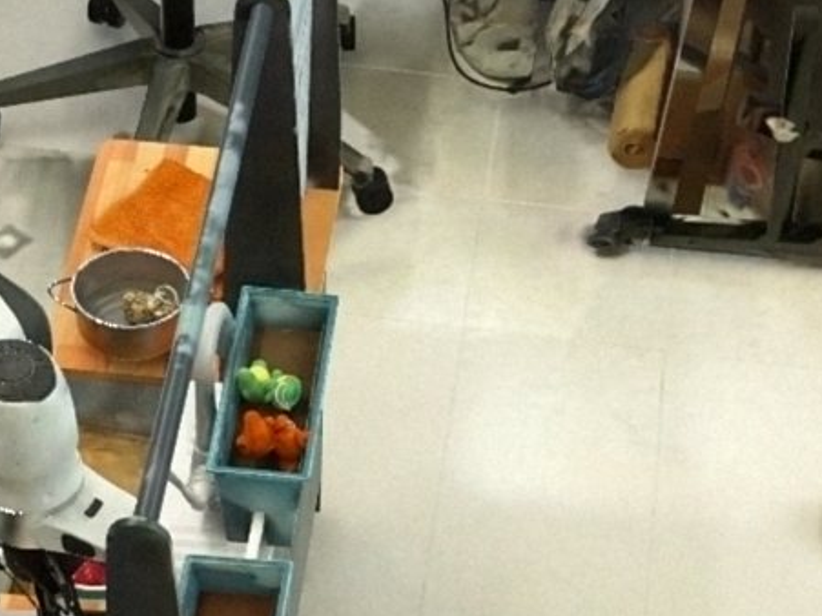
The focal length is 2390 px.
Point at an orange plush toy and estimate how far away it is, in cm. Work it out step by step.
Position in the image: (254, 443)
Edge pixels: (244, 428), (302, 450)
Size in pixels = √((302 − 244)² + (450 − 428)²) = 62 px
Actual size ≈ 6.1 cm
Depth = focal length × actual size ÷ size in pixels = 2390 × 6.1 ÷ 62 = 235.1 cm
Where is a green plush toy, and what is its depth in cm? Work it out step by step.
Position in the image: (250, 389)
Edge pixels: (237, 371), (296, 401)
Size in pixels = √((296 − 237)² + (401 − 371)²) = 66 px
Actual size ≈ 6.7 cm
Depth = focal length × actual size ÷ size in pixels = 2390 × 6.7 ÷ 66 = 242.6 cm
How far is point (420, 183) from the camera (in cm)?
377.2
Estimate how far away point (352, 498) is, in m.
3.303
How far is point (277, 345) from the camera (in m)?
2.486
